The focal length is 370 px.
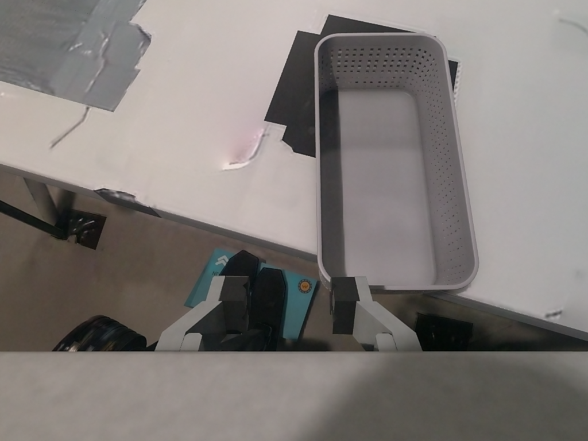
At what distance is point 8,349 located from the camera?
953 mm

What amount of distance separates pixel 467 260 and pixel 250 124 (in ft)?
0.606

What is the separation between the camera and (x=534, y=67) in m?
0.303

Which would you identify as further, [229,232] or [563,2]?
[563,2]

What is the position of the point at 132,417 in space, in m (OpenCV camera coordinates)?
(-0.039, 0.048, 0.090)

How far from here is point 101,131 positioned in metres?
0.291

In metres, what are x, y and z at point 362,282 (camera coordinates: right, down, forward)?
(0.027, 0.025, 0.148)

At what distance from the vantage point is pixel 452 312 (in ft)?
3.158

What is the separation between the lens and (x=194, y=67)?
30.9cm

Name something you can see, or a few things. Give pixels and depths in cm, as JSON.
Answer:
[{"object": "grey container", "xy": [364, 211], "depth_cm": 26.4}]

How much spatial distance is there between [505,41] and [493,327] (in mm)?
837

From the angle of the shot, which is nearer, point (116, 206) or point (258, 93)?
point (258, 93)

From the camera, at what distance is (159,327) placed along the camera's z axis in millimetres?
964

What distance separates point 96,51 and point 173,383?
31.9 cm

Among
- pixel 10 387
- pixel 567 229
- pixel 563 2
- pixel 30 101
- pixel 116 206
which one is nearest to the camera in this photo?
pixel 10 387

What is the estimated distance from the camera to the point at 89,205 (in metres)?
1.076

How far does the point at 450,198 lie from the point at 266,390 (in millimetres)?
178

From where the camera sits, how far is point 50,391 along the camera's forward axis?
3.77 inches
